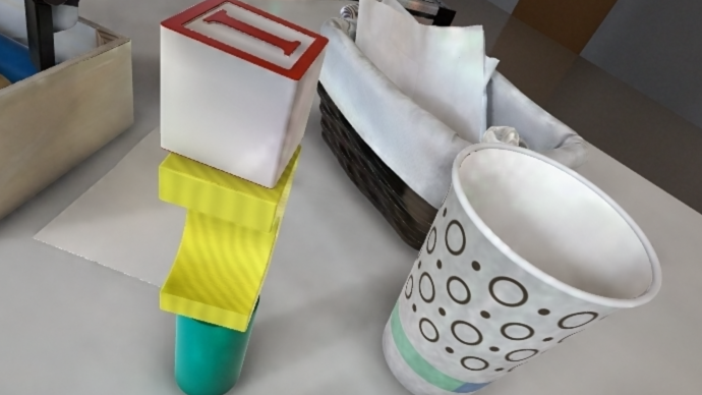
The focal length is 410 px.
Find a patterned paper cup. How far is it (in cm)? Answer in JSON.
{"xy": [550, 259], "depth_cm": 20.7}
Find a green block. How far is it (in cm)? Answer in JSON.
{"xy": [201, 352], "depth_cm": 15.2}
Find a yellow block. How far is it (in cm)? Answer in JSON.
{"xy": [240, 246], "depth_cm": 13.9}
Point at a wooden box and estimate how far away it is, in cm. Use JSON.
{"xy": [57, 111], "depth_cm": 21.5}
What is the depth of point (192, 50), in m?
0.084
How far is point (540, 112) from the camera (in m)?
0.322
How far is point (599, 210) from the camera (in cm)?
18.7
